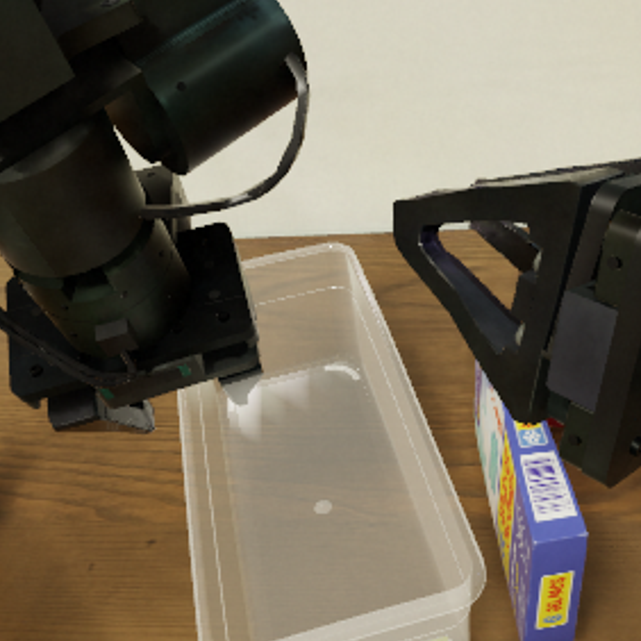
(1) Estimate how far from the lens the blue box seen at x=544, y=555 is. (Unit: centimetres)
Solution: 36.1 cm
(2) How far does the clear plastic container seen at x=394, y=571 lie from the point of view of this shot, in centimetres?
Solution: 47.6 cm
(3) i need the depth for pixel x=612, y=110
(Unit: centimetres)
Solution: 67.8 cm
(4) What's the camera depth reading for pixel x=437, y=98, in centimetres?
Solution: 70.1 cm
